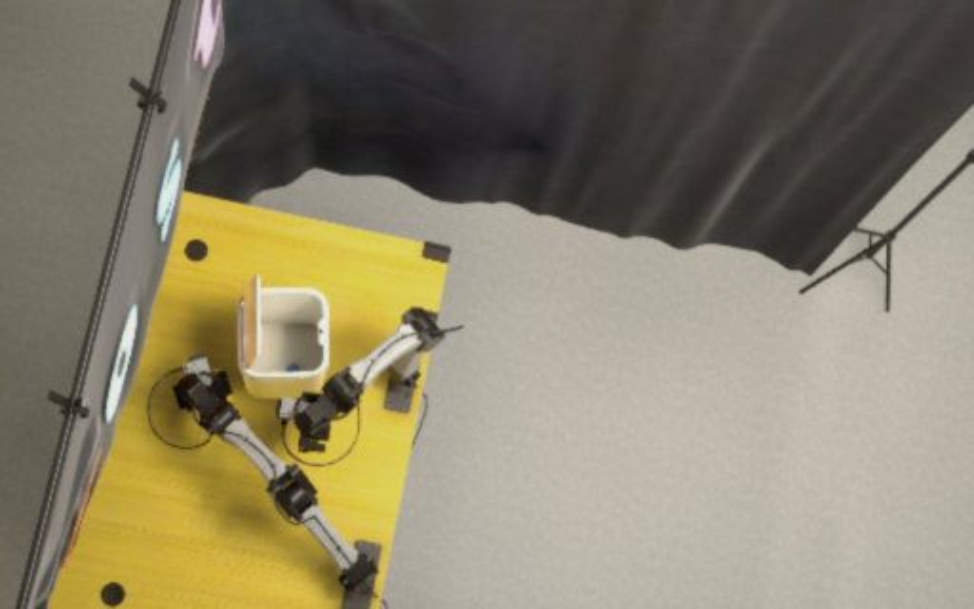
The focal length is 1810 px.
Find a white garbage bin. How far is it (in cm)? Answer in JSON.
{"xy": [284, 337], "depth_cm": 463.5}
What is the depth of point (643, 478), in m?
5.392
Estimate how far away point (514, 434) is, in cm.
538.8
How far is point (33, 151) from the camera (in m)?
5.473
